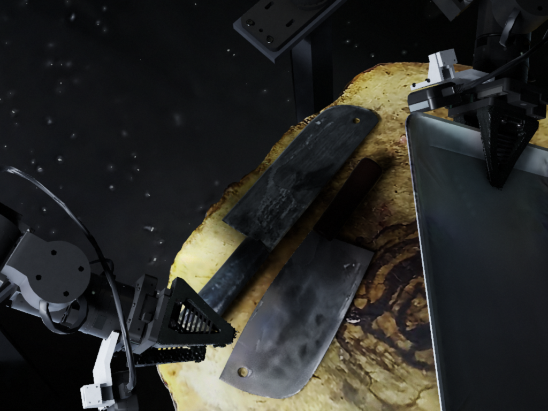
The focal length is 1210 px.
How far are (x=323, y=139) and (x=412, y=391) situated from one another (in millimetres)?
343

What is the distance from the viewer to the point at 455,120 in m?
1.263

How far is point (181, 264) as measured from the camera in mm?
1509

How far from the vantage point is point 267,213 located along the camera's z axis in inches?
59.32

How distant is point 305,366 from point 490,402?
0.367m

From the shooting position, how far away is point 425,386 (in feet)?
4.650

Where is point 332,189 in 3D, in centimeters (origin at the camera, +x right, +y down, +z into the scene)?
(7.3, -2.0, 152.6)

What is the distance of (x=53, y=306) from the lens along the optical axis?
1.087m

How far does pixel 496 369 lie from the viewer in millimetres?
1130

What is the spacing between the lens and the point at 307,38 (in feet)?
5.574

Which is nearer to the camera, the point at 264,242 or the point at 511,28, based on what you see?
the point at 511,28

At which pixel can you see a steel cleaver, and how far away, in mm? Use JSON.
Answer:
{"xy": [273, 368], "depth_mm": 1440}

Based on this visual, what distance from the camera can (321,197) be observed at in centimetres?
152.4

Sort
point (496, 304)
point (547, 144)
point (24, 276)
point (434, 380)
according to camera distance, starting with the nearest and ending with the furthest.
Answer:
1. point (24, 276)
2. point (496, 304)
3. point (434, 380)
4. point (547, 144)

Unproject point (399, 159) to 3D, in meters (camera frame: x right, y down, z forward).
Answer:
(0.159, -0.059, 1.534)

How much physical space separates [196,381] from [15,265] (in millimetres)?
438

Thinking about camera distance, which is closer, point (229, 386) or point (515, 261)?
point (515, 261)

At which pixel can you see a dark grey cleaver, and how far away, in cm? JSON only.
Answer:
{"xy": [333, 142], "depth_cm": 154.3}

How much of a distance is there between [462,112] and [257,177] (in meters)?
0.367
